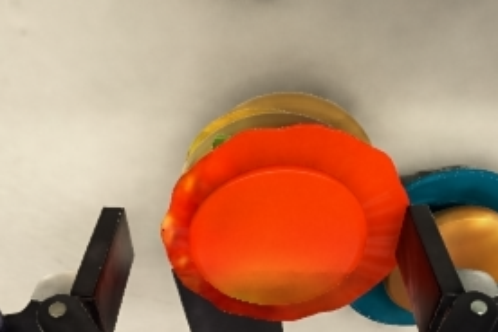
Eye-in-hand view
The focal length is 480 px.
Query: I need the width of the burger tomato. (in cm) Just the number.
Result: 7.4
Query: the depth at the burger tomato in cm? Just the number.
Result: 13.2
